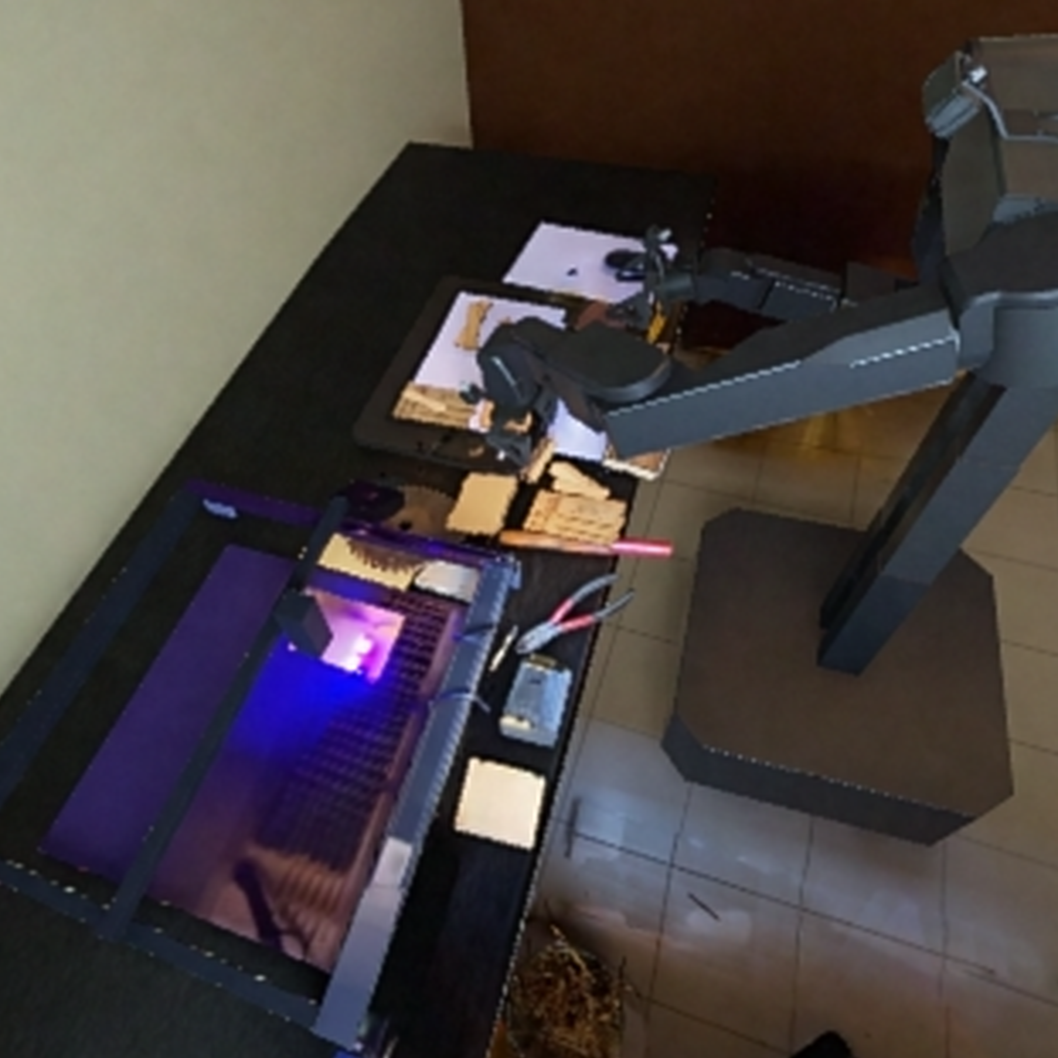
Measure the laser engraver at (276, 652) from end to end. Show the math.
Real span ~ 63.2 cm
Edge pixels: (145, 949), (354, 479)
Apparent span = sqrt((354 - 145)**2 + (949 - 479)**2) = 514 px
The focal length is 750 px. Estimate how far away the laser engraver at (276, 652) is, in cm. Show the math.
Depth = focal length * real span / apparent span = 750 * 63.2 / 514 = 92.2 cm
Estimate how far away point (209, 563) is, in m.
1.170
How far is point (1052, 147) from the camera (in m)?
0.715
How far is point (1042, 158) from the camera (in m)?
0.707
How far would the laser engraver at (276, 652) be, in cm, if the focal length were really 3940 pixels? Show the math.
Depth = focal length * real span / apparent span = 3940 * 63.2 / 514 = 484.5 cm
